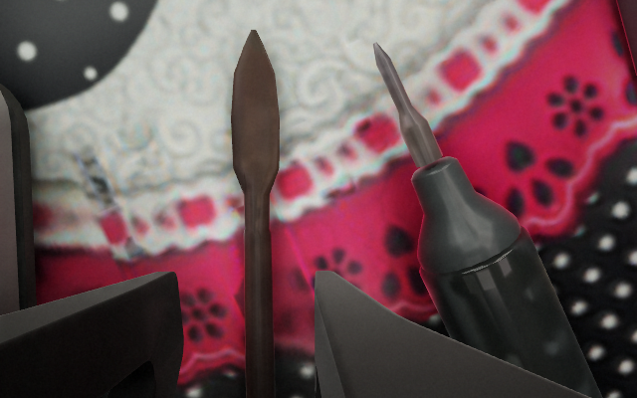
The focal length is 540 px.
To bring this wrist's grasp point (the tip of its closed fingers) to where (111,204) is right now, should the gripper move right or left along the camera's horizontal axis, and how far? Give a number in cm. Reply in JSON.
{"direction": "left", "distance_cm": 2.4}

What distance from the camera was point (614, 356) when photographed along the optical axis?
0.095m

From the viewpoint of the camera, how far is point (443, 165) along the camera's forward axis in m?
0.077

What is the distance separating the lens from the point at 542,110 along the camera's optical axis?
8.8 cm

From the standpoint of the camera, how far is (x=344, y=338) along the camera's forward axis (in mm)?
40

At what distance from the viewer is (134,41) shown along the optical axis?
0.086m

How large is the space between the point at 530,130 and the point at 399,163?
22 millimetres

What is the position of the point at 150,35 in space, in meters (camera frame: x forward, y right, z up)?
(0.086, -0.027, 0.026)

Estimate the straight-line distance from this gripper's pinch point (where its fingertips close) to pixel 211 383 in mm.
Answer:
21

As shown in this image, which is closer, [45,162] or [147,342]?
[147,342]

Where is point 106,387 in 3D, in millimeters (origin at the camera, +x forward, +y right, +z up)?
(56, -22, -20)

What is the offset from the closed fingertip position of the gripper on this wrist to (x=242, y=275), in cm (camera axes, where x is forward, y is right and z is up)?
(0.8, -0.2, 0.4)

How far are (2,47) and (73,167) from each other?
0.86 inches

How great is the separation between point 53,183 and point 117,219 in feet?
0.040

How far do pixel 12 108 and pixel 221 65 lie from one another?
3.3 cm

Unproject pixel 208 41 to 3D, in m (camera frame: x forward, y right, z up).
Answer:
(0.086, -0.018, 0.025)

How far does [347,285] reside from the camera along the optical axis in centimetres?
6.6

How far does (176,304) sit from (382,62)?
0.155ft

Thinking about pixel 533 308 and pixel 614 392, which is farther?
pixel 614 392

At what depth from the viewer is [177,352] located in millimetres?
82

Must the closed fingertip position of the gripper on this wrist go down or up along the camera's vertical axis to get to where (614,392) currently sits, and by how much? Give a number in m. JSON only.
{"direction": "down", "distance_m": 0.017}

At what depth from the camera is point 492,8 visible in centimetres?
8.6

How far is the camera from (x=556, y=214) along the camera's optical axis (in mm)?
91

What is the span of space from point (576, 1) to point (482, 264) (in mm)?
46
